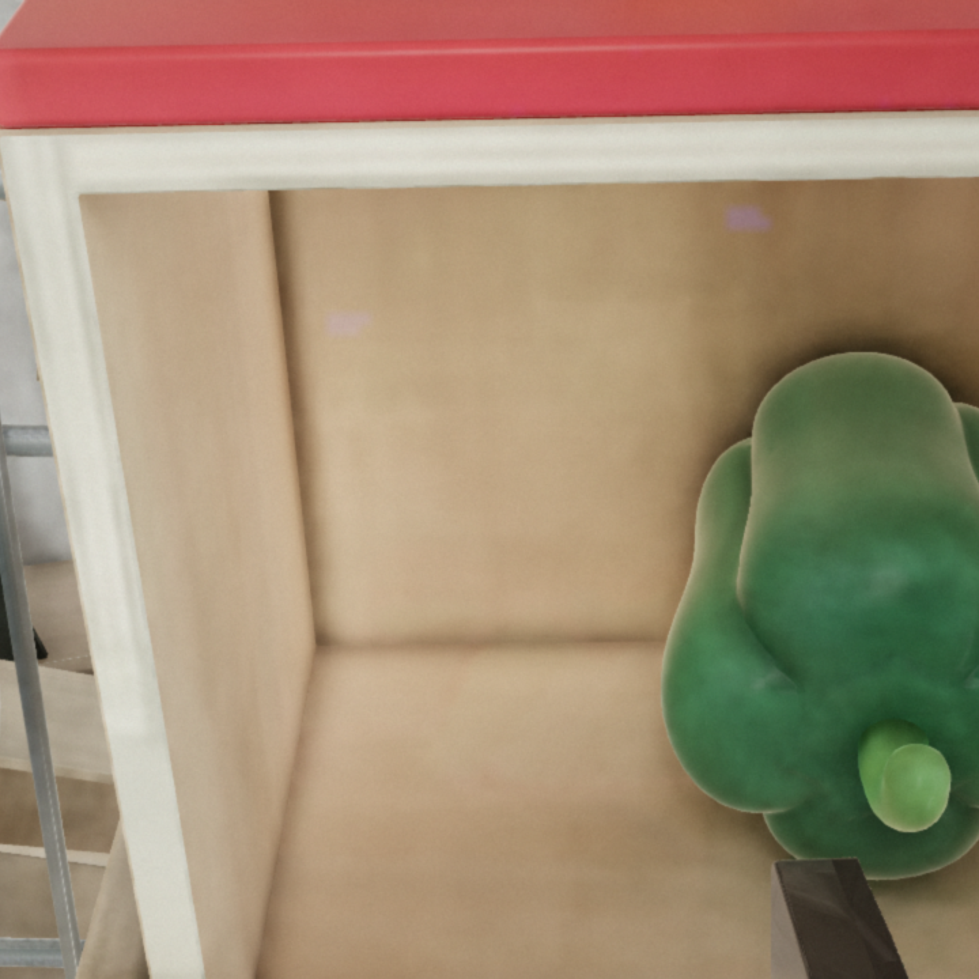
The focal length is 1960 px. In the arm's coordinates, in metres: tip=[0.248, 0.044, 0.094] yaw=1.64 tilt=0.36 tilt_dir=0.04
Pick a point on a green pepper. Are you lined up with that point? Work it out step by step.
Green pepper: pixel (883, 696)
Where the gripper would land: (866, 648)
Error right in the picture ≈ 0.003 m
Error up in the picture ≈ -0.007 m
Picture right, in the arm's axes = (cos(yaw), sin(yaw)) = (cos(1.64), sin(1.64)) = (-0.069, 0.998)
Picture up, in the arm's axes = (-sin(yaw), cos(yaw)) = (-0.998, -0.069)
Move = error right × picture right + error up × picture up = 0.003 × (-0.069, 0.998) + (-0.007) × (-0.998, -0.069) = (0.007, 0.003) m
Target = tip + move = (0.248, 0.044) + (0.007, 0.003) = (0.255, 0.047) m
Distance to move = √(0.007² + 0.003²) = 0.008 m
Lined up (within 0.02 m)? 0.008 < 0.02, so yes
